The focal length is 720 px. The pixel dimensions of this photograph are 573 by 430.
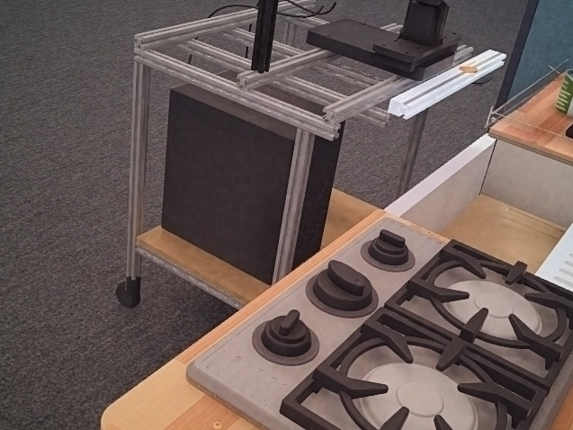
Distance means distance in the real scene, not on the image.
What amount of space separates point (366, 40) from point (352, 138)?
3.367 feet

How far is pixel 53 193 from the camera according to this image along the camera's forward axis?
1.664m

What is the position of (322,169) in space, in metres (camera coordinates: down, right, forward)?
(-0.074, 0.058, 1.167)

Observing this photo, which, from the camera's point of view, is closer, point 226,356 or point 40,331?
point 226,356

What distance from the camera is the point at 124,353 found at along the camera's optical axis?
4.080ft

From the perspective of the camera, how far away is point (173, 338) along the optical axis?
129.5cm

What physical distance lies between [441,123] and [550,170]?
4.896ft

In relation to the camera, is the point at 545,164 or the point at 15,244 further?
the point at 15,244

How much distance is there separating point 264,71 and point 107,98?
1.275 m

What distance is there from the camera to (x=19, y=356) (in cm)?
120.2

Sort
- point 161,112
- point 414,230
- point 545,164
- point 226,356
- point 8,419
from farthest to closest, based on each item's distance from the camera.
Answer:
point 161,112 → point 8,419 → point 545,164 → point 414,230 → point 226,356

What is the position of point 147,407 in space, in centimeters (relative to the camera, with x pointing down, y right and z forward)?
(12.2, -8.8, 45.5)

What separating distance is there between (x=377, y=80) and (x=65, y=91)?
1.343 meters

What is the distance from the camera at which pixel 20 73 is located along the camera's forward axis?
225.4 centimetres

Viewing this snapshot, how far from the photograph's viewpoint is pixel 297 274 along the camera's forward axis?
60.4 cm

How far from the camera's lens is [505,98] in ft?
4.596

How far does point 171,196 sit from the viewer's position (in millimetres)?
1240
